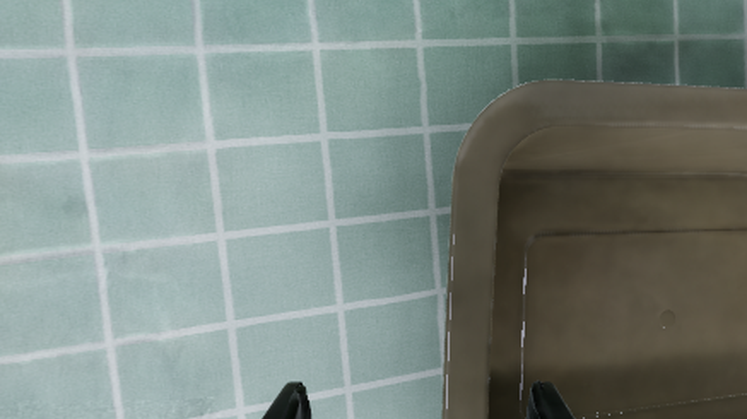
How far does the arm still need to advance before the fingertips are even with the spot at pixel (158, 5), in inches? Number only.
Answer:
5
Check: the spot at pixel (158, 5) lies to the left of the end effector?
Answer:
yes
